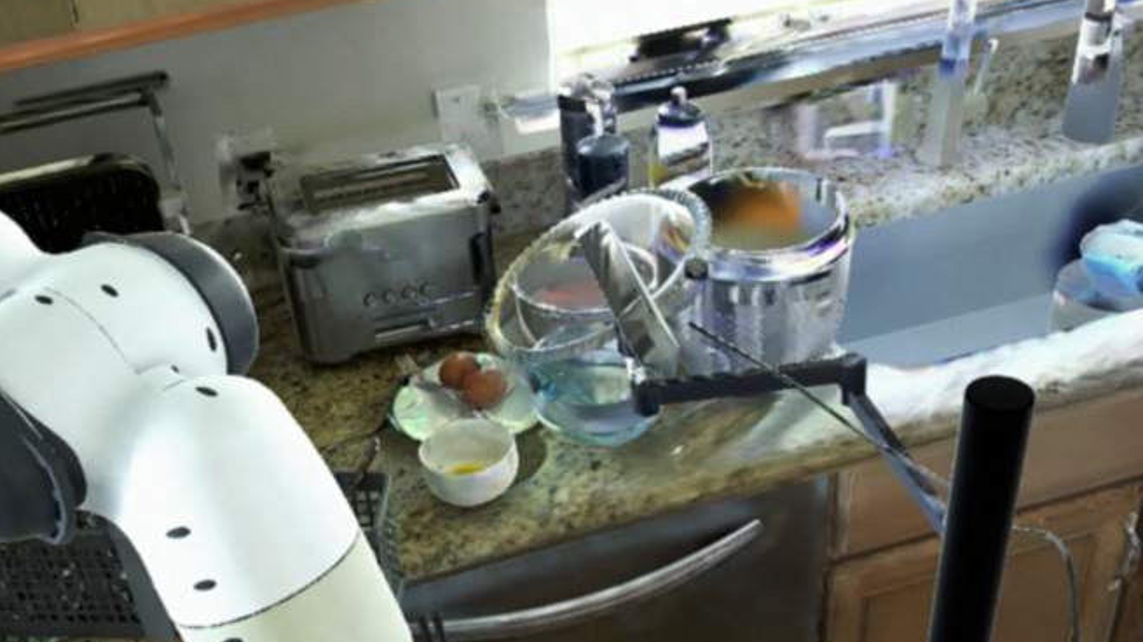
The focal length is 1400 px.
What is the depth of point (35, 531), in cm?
70.8
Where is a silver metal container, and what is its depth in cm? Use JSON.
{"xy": [786, 199], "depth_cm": 164.3}
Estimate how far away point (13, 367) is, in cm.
69.1
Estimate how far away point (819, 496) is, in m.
1.631
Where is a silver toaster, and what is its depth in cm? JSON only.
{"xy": [421, 218], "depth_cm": 166.5}
